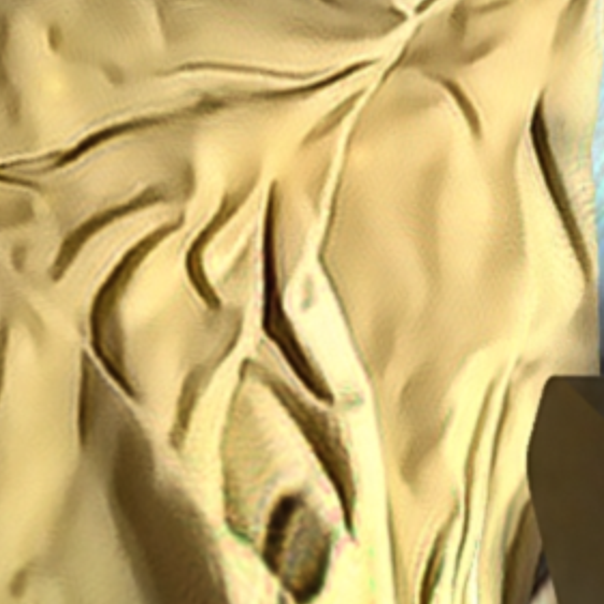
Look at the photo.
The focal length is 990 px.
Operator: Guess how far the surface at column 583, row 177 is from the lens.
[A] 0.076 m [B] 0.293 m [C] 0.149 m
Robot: [B] 0.293 m
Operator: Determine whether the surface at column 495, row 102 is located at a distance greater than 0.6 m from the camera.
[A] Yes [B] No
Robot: [B] No
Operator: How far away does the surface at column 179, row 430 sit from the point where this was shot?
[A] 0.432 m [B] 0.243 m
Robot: [B] 0.243 m
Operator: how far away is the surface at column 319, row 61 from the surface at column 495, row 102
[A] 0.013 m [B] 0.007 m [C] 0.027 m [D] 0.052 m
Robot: [D] 0.052 m
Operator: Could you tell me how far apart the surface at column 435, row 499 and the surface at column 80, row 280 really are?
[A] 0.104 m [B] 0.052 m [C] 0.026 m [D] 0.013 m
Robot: [A] 0.104 m
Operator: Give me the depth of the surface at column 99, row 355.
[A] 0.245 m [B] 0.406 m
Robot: [A] 0.245 m
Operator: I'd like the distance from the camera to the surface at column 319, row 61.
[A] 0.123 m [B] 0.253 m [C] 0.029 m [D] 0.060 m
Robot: [B] 0.253 m
